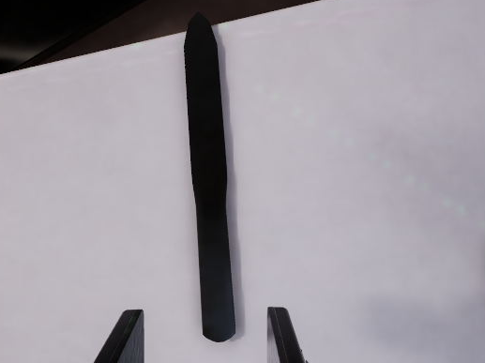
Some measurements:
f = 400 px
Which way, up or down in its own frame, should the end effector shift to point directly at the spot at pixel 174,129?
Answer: Shift up.
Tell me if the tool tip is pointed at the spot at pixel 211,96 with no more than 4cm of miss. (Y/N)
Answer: N
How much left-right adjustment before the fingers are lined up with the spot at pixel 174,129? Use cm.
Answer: About 1.8cm left.
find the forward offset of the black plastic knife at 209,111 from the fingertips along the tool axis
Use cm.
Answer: 6.3cm or so.
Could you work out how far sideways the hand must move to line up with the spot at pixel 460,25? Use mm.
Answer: Probably 115mm right.
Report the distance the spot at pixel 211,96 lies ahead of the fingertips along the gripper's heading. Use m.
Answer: Estimated 0.063m.
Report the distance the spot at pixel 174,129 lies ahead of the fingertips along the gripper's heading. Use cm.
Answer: 6.6cm ahead.
